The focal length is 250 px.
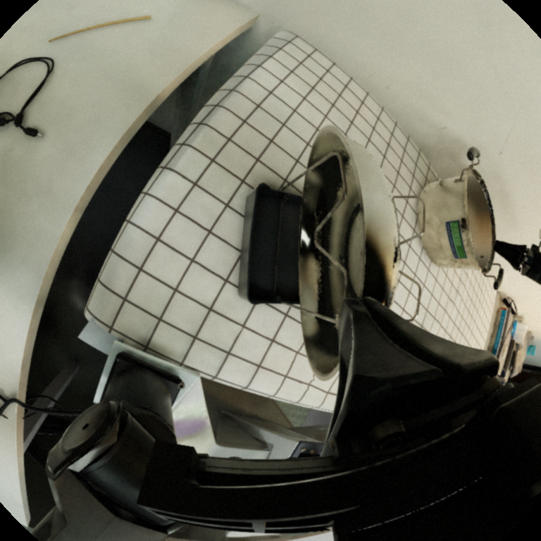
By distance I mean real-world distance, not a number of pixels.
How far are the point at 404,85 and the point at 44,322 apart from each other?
1.410 meters

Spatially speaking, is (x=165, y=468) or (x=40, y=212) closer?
(x=165, y=468)

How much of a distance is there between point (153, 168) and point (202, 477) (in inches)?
43.19

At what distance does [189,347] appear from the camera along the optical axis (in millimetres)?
271

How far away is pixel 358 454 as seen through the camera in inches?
1.82

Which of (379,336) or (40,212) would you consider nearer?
(379,336)

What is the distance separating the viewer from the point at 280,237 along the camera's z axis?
1.037 feet

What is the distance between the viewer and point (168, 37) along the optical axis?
237mm

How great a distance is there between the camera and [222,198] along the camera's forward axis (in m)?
0.285

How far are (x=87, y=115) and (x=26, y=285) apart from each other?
8.87 inches

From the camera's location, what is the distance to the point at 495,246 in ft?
1.150

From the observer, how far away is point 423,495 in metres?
0.020

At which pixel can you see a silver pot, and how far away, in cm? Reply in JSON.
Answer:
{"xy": [460, 203], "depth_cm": 34.7}

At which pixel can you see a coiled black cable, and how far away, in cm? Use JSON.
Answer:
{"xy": [32, 132], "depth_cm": 16.9}

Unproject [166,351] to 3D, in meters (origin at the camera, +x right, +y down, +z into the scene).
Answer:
(-0.123, 0.095, 0.261)

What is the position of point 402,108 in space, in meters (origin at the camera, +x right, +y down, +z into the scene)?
(0.282, -0.347, 0.390)

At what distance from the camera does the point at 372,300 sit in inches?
4.21

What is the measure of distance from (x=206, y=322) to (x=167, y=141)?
3.190 ft

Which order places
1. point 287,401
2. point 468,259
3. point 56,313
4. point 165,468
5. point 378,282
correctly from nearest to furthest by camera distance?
point 165,468
point 378,282
point 287,401
point 468,259
point 56,313
